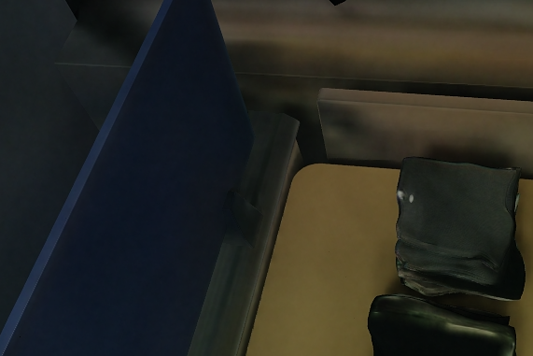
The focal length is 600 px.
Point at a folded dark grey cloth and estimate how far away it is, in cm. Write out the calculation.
Location: (441, 234)
Edges: (398, 214), (513, 228)
Size in the image = sqrt((513 - 398)^2 + (228 - 214)^2) = 116 px
True size: about 14.4 cm
Depth = focal length * true size / size in the image = 600 * 14.4 / 116 = 74.5 cm
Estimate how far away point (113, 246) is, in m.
0.517
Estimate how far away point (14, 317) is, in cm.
41.0
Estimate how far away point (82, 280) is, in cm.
47.7
